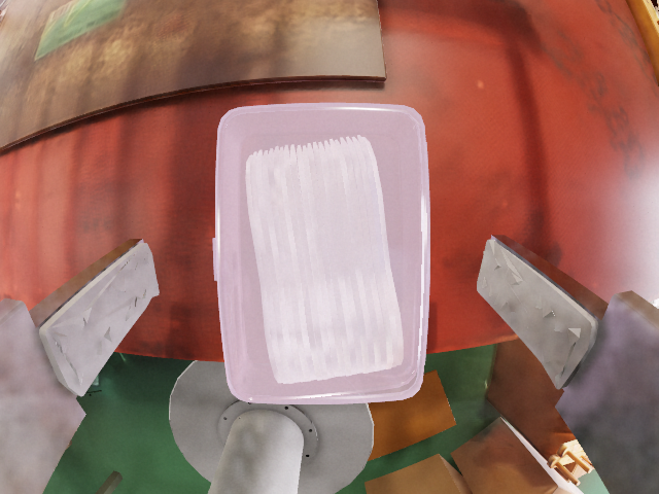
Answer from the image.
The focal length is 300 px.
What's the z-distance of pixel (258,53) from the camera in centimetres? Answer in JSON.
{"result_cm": 9.6}
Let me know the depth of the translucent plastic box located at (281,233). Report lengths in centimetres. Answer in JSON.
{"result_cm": 7.7}
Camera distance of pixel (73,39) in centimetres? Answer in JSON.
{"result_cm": 9.0}
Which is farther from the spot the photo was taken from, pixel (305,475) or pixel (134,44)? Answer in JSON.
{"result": "pixel (305,475)"}
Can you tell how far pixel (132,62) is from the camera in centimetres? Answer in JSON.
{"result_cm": 9.3}
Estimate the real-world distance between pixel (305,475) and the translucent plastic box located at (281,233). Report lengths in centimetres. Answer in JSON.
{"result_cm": 84.5}
